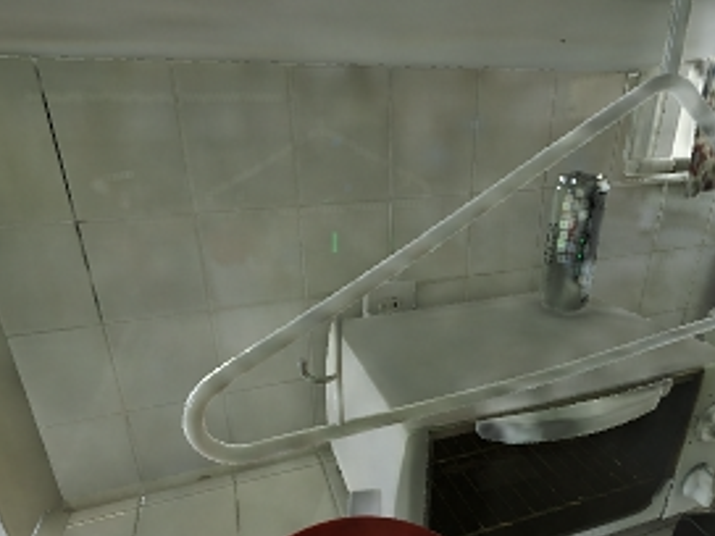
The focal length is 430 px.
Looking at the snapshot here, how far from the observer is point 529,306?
0.53m

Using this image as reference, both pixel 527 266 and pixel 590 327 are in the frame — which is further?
pixel 527 266

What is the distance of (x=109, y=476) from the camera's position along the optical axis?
0.50 meters

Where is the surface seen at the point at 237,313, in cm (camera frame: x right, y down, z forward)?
(-14.0, 5.7, 49.8)

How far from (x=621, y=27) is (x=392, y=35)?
17.6 centimetres

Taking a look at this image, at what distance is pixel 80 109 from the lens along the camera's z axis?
0.41m

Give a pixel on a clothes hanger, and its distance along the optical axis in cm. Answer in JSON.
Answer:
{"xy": [671, 77], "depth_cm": 18.6}

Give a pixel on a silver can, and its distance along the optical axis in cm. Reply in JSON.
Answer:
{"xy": [584, 193], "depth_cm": 46.7}

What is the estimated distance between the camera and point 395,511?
1.025 ft

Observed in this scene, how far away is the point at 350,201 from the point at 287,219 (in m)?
0.08

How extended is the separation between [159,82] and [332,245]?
0.24 metres

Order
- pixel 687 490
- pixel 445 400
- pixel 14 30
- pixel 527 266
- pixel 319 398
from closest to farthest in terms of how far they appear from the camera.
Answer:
1. pixel 445 400
2. pixel 14 30
3. pixel 687 490
4. pixel 319 398
5. pixel 527 266

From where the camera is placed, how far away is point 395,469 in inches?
12.22

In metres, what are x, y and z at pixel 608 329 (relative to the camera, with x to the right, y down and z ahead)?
(0.276, 0.070, 0.461)

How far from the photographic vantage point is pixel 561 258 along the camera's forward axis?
0.49m

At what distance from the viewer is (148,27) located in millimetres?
306

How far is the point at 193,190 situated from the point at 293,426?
325mm

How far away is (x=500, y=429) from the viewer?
1.028 feet

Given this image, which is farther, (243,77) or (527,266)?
(527,266)
